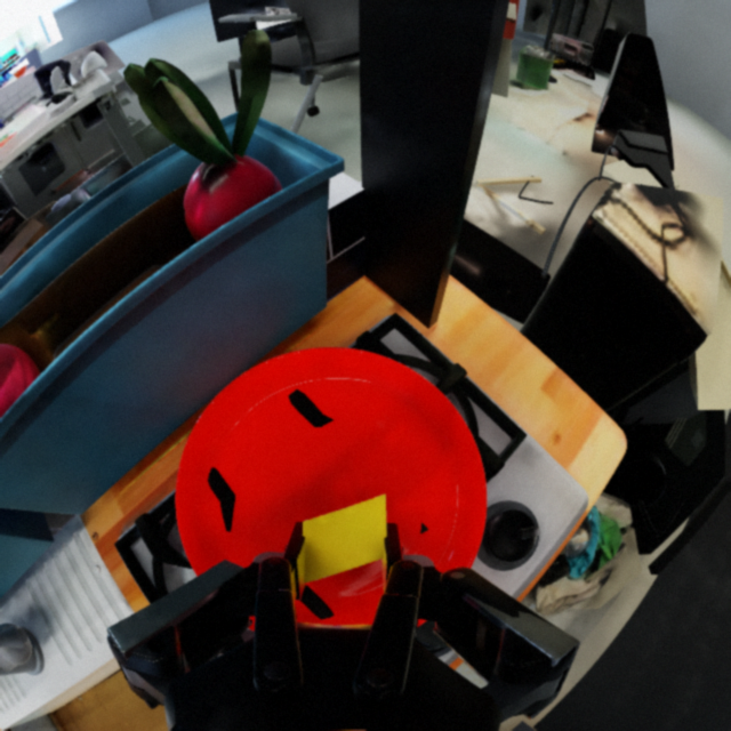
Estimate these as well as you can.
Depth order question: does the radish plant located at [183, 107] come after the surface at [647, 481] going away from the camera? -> No
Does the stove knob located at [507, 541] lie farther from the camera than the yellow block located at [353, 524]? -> Yes
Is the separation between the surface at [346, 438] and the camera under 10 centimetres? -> No
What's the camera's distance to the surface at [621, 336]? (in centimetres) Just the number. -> 45.6
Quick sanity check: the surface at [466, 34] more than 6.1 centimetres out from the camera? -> Yes
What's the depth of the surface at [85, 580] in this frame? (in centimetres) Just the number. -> 20.5
